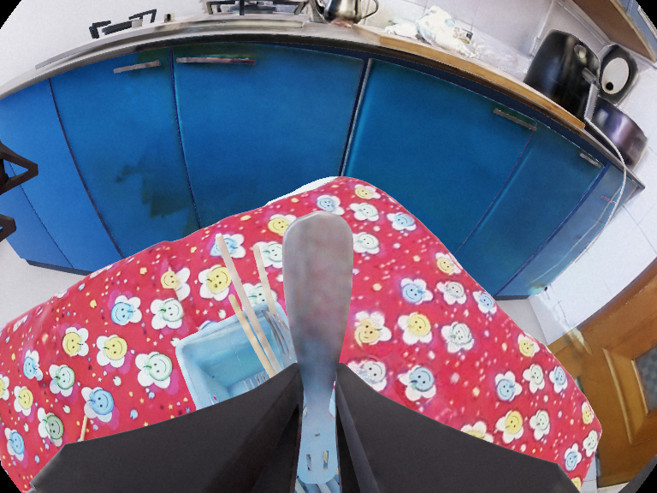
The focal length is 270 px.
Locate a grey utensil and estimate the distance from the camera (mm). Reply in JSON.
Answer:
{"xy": [329, 289], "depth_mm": 62}

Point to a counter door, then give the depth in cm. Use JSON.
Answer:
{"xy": [550, 169], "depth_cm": 59.4}

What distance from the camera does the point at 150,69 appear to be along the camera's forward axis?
0.391 m

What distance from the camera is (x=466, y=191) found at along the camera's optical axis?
65.8 cm

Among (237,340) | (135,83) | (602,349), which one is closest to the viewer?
(237,340)

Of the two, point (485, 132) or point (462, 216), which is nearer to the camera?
point (485, 132)

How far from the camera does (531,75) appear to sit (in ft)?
2.103

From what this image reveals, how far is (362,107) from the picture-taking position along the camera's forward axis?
19.80 inches

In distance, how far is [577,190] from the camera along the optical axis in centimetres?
64.3

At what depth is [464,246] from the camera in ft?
2.797

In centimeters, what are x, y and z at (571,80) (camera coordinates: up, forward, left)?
(53.0, 50.0, -77.7)

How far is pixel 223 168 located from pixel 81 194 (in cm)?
52.8

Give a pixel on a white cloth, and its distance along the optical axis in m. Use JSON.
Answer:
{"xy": [425, 32], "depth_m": 0.425}

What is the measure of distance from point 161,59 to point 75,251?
920mm

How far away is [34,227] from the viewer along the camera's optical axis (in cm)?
65.9

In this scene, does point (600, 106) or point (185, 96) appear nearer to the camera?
point (185, 96)

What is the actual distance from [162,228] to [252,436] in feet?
2.922

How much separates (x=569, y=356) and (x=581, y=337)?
12.5 centimetres

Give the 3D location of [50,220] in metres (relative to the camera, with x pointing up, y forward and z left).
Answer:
(0.101, 0.647, 1.074)

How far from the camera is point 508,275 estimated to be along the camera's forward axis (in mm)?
1031
